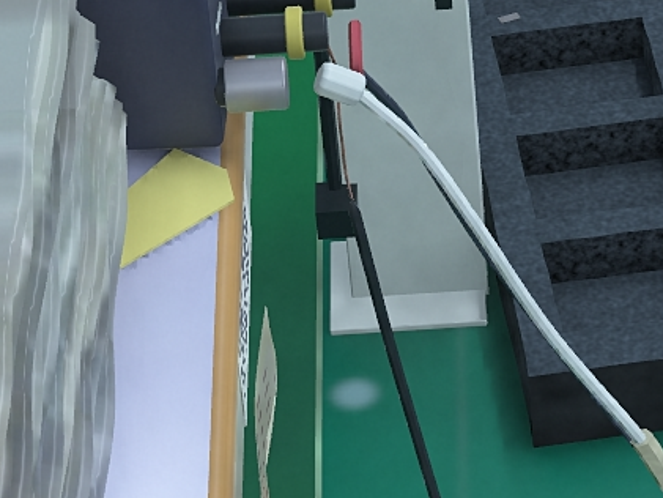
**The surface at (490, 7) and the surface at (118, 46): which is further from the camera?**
I'd go with the surface at (490, 7).

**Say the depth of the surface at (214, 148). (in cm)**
Depth: 130cm.

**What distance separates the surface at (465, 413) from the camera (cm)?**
It's roughly 156cm from the lens.

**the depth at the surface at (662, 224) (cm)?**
That's 159cm.

